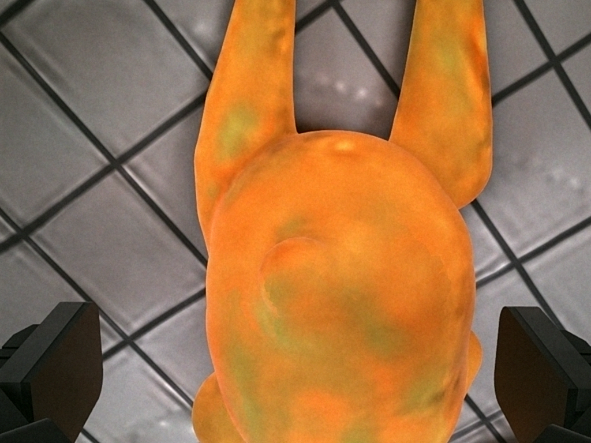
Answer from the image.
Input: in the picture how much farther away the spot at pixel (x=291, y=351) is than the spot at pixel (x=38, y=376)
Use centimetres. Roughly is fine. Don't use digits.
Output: three centimetres
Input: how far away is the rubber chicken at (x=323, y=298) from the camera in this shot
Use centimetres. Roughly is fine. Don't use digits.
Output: thirteen centimetres
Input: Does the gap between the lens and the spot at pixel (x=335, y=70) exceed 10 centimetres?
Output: yep
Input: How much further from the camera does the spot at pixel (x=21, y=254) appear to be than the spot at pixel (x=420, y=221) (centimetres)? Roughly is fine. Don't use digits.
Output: six centimetres
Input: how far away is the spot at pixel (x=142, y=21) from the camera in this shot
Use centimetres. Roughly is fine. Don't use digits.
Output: eighteen centimetres
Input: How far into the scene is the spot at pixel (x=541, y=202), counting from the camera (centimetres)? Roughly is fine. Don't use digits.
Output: twenty centimetres
